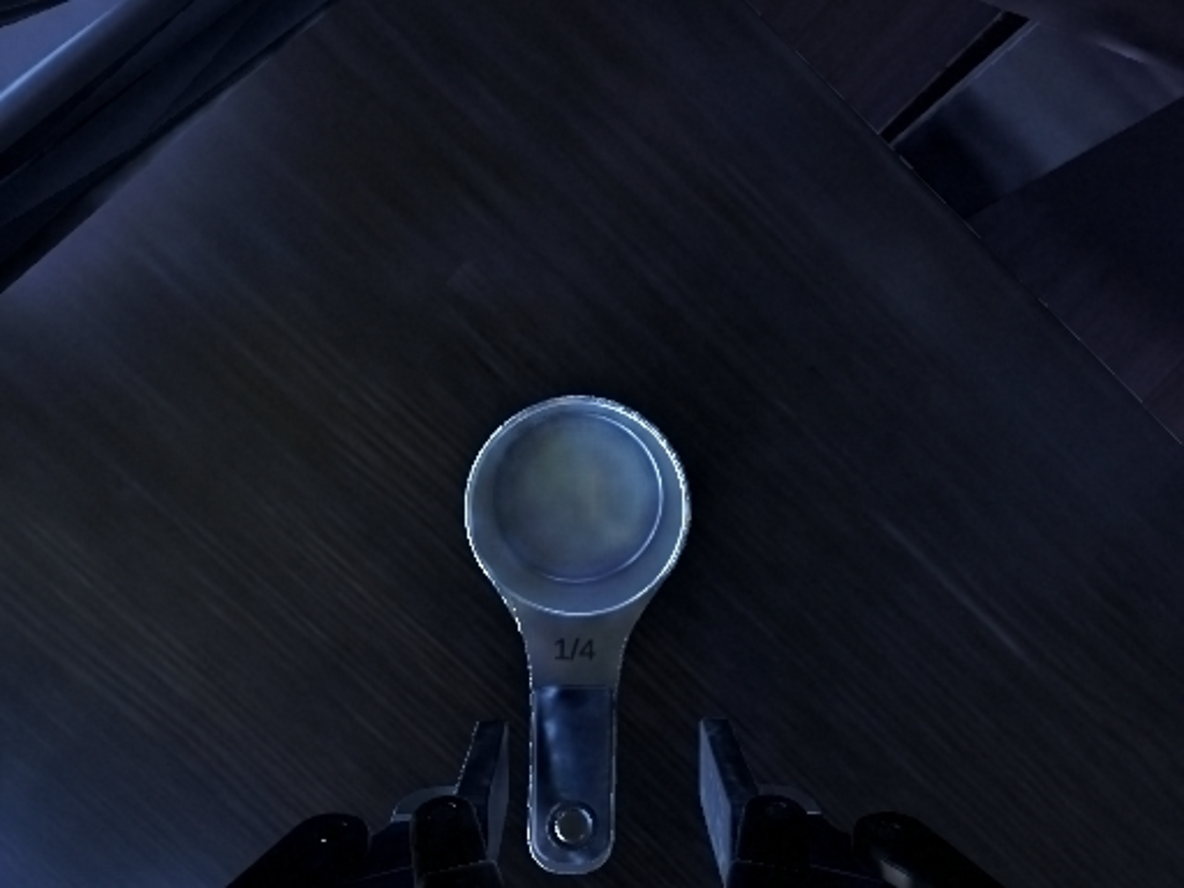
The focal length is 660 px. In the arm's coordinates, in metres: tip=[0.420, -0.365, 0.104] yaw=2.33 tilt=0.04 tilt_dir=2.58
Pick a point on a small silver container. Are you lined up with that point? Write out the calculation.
Small silver container: pixel (567, 500)
Where the gripper would land: (602, 738)
Gap right in the picture ≈ -0.009 m
Gap up in the picture ≈ 0.060 m
Picture right, in the arm's axes = (cos(yaw), sin(yaw)) = (cos(2.33), sin(2.33)) = (-0.688, 0.725)
Picture up, in the arm's axes = (-sin(yaw), cos(yaw)) = (-0.725, -0.688)
Move = gap right * picture right + gap up * picture up = -0.009 * (-0.688, 0.725) + 0.060 * (-0.725, -0.688) = (-0.037, -0.048) m
New position = tip + move = (0.420, -0.365) + (-0.037, -0.048) = (0.383, -0.413) m
Length of the move = sqrt((-0.037)^2 + (-0.048)^2) = 0.061 m
Lined up (within 0.02 m)? 0.061 >= 0.02, so no
